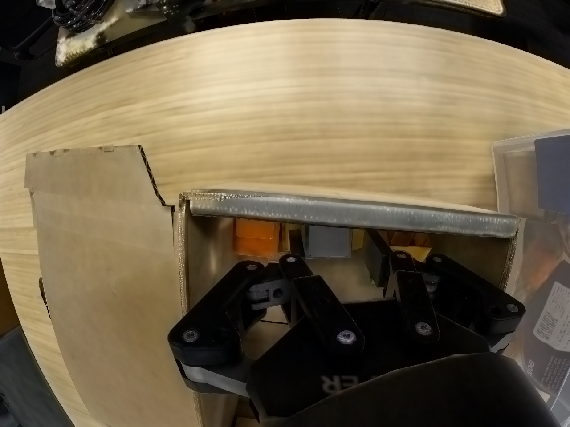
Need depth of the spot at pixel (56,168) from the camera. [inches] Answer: 4.6
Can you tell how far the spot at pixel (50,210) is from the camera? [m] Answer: 0.127
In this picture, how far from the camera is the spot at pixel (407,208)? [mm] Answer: 98
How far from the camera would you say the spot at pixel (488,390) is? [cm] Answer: 2.9
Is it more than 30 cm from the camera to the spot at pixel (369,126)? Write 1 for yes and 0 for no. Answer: 0
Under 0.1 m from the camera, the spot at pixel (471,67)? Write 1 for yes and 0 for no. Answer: 0
